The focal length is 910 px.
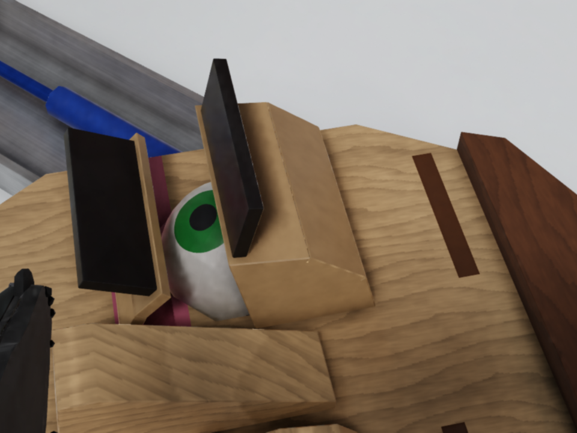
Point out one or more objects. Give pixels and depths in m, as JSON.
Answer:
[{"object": "blue-handled utensil", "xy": [87, 112], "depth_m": 0.318}]

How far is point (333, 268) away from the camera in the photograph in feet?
0.730

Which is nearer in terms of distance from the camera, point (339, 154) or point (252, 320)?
point (252, 320)

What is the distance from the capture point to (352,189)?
266 mm

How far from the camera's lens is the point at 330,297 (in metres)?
0.234

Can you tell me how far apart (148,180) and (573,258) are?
0.374 feet

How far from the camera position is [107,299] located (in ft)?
0.797

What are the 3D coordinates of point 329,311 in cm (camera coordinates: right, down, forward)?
(1.1, 2.5, 24.0)

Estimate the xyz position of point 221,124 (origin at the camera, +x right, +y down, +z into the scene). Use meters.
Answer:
(-0.016, -0.022, 0.220)

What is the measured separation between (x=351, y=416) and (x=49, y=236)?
99 mm

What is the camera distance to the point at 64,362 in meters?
0.201

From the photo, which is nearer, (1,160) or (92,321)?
(92,321)

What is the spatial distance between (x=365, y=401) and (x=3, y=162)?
14.9 centimetres

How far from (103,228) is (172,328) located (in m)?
0.030

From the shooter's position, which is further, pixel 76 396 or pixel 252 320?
pixel 252 320

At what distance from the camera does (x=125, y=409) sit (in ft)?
0.660

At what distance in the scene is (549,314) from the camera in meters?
0.232

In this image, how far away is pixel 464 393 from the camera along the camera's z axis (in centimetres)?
22.8
